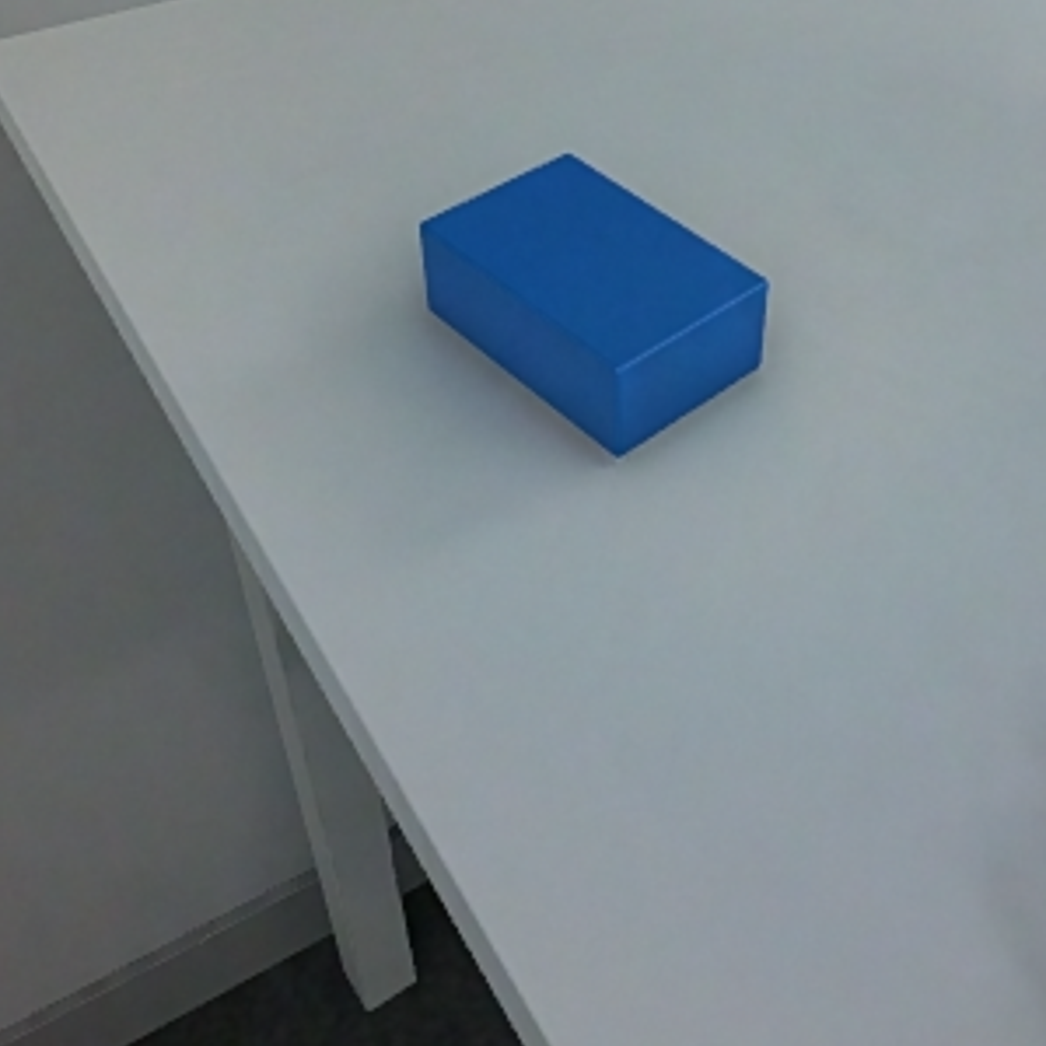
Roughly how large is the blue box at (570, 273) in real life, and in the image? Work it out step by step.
True size ~ 9.7 cm
Edges: (472, 196), (720, 391)
Apparent size = sqrt((720 - 472)**2 + (391 - 196)**2) = 315 px
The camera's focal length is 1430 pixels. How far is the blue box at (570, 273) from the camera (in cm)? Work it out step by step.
Depth = focal length * true size / apparent size = 1430 * 9.7 / 315 = 44.0 cm
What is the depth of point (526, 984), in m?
0.29
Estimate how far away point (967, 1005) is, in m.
0.29
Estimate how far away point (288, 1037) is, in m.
1.01
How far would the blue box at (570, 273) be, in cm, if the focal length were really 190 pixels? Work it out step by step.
Depth = focal length * true size / apparent size = 190 * 9.7 / 315 = 5.9 cm
